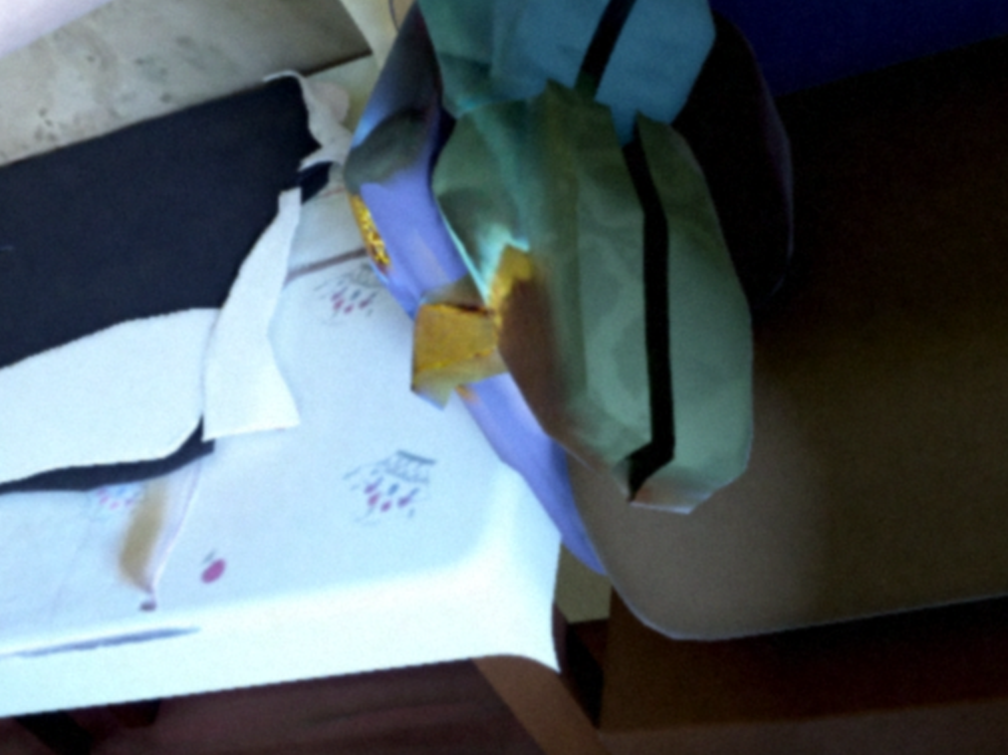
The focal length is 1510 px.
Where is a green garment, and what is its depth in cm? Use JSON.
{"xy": [654, 337], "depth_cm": 65.2}
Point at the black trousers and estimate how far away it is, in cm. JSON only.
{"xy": [126, 281], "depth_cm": 110.1}
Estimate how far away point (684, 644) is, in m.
0.804
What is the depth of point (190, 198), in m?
1.142
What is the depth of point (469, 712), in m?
1.701
